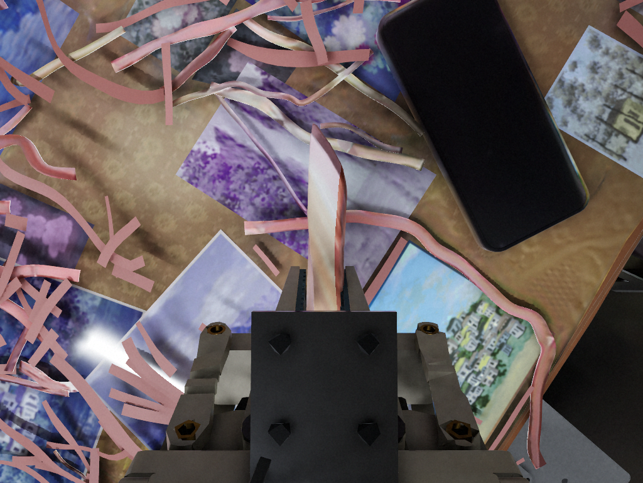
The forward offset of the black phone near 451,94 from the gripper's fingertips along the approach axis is 0.126 meters.
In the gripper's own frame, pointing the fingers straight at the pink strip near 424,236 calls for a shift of 0.073 meters to the right and 0.014 meters down.
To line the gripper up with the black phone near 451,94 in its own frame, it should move 0.087 meters to the right and 0.081 meters up.
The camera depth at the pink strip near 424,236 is 0.313 meters.
